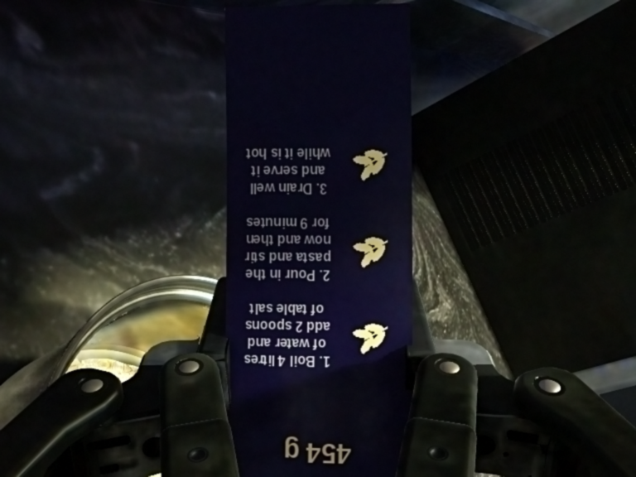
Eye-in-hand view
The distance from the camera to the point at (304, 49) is 14.1 centimeters.
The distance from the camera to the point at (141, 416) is 13.0 centimeters.
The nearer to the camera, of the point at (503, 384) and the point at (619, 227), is the point at (503, 384).
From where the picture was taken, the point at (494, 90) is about 74.8 centimeters away.
